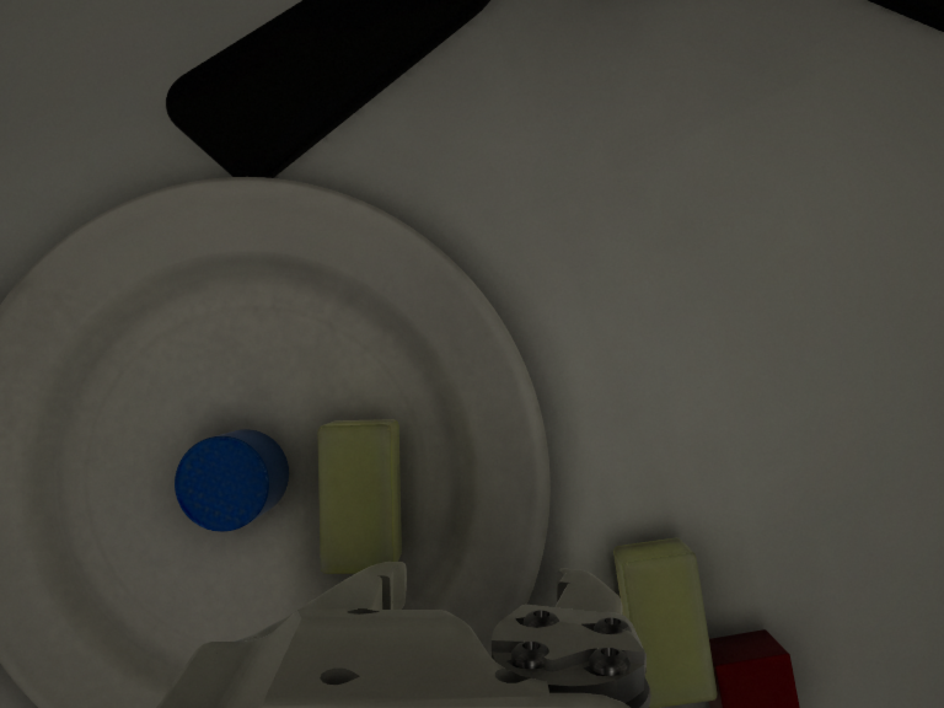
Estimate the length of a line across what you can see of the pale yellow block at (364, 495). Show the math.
Real size ≈ 2.4 cm
Endpoints: (318, 497), (400, 495)
Size in the image = √((400 − 318)² + (497 − 495)²) = 82 px
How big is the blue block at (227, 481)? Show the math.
Real size ≈ 3.2 cm
Endpoints: (177, 498), (287, 462)
Size in the image = √((287 − 177)² + (498 − 462)²) = 116 px
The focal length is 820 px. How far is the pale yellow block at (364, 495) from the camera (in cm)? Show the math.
Distance = focal length × real size / size in the image = 820 × 2.4 / 82 = 24.0 cm
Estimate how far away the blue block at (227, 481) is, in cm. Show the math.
Distance = focal length × real size / size in the image = 820 × 3.2 / 116 = 22.6 cm
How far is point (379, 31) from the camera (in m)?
0.23
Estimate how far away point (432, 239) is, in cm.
24.2
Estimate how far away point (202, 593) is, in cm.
24.2
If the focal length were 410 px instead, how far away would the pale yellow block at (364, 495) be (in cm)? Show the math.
Distance = focal length × real size / size in the image = 410 × 2.4 / 82 = 12.0 cm
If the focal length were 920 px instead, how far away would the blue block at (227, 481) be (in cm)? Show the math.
Distance = focal length × real size / size in the image = 920 × 3.2 / 116 = 25.4 cm
